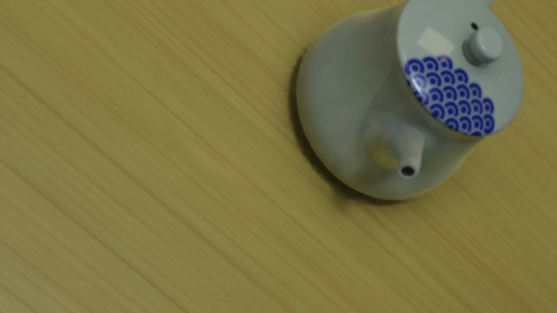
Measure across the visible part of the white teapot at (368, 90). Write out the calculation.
Actual size ≈ 8.1 cm
Edge pixels: (330, 26), (428, 191)
Apparent size = √((428 − 330)² + (191 − 26)²) = 192 px
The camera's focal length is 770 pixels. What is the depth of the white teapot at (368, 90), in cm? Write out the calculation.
Distance = focal length × actual size / apparent size = 770 × 8.1 / 192 = 32.5 cm
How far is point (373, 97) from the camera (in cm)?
29.8
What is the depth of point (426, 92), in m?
0.28
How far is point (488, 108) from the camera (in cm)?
29.5
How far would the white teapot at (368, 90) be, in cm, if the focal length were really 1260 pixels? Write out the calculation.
Distance = focal length × actual size / apparent size = 1260 × 8.1 / 192 = 53.2 cm
